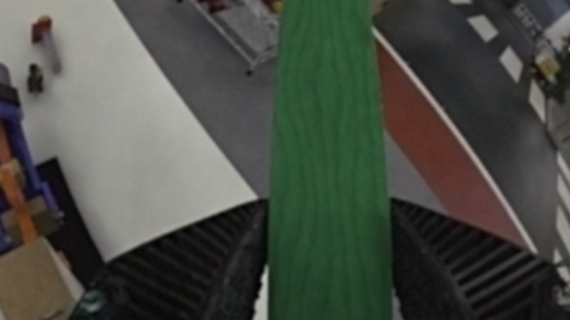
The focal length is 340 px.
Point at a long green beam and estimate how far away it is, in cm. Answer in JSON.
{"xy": [325, 59], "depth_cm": 9.8}
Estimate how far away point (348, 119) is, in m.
0.09
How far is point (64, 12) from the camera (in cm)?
46.7
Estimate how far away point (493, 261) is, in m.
0.06
